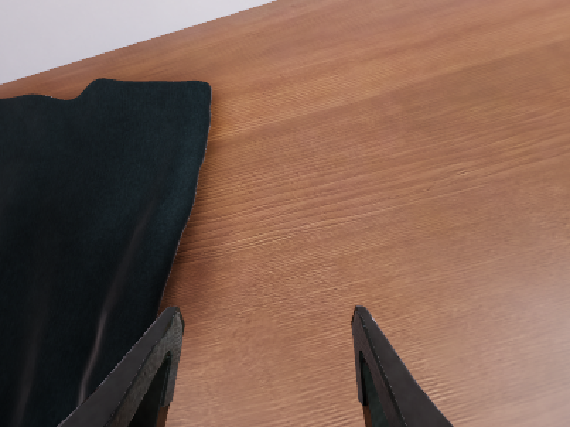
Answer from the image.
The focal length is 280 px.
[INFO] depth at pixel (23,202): 23.8 cm.
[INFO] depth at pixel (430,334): 19.4 cm.
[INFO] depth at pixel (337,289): 20.7 cm.
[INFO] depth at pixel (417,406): 7.1 cm.
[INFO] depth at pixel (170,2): 25.6 cm.
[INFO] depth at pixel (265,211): 22.7 cm.
